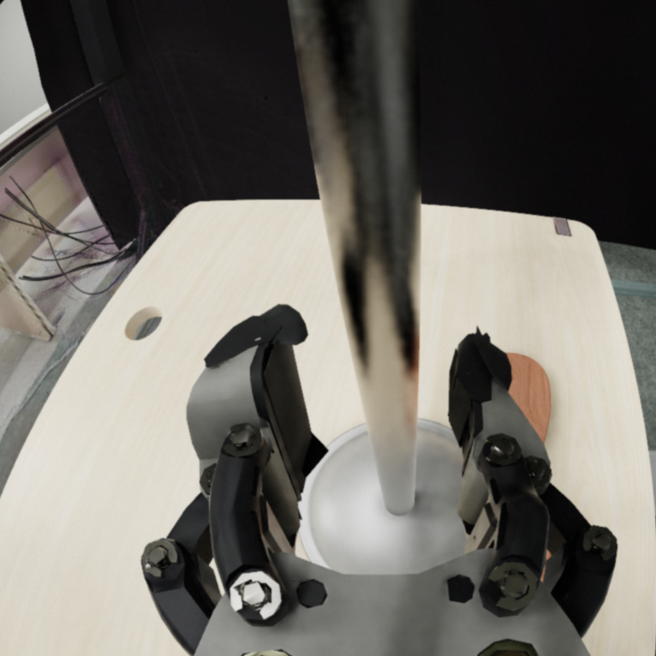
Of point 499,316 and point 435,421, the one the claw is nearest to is point 435,421.
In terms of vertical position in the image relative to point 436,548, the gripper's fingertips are further up.
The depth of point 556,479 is 26.8 centimeters.
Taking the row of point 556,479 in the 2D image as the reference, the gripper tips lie above it.
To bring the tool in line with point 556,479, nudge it right.
